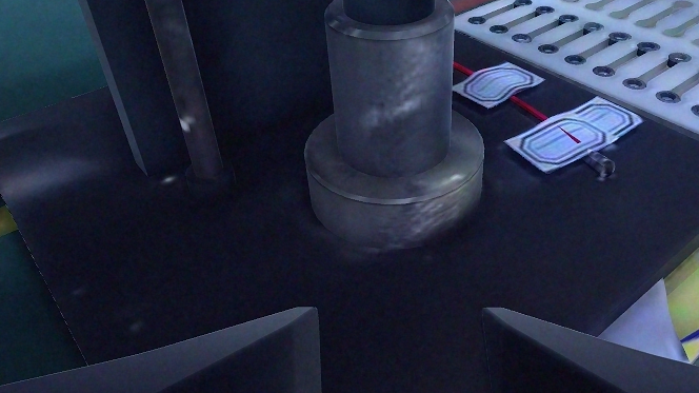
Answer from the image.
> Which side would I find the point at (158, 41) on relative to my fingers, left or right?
left
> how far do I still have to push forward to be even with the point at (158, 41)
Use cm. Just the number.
11.2
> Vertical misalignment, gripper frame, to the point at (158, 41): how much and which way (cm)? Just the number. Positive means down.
-3.3
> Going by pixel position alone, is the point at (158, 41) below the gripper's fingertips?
no
